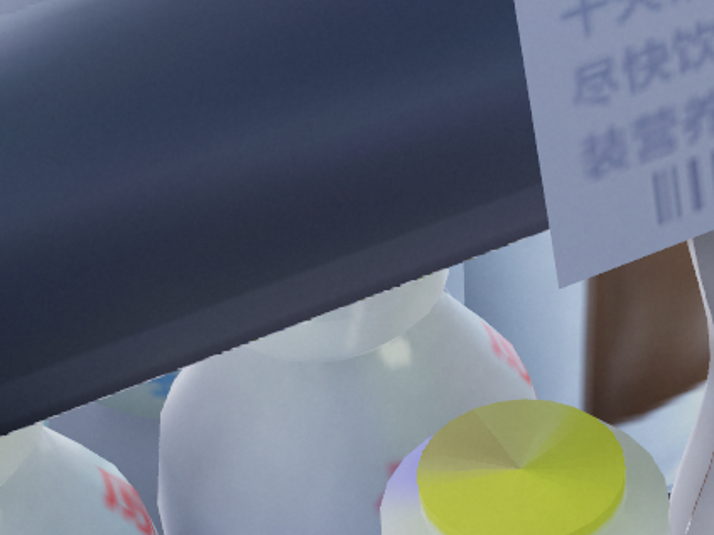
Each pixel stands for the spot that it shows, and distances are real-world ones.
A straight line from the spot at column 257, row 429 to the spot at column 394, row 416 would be 0.02 m long.
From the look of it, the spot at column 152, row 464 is 0.38 m from the camera.
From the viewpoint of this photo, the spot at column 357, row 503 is 0.33 m away.
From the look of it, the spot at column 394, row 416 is 0.33 m from the camera.
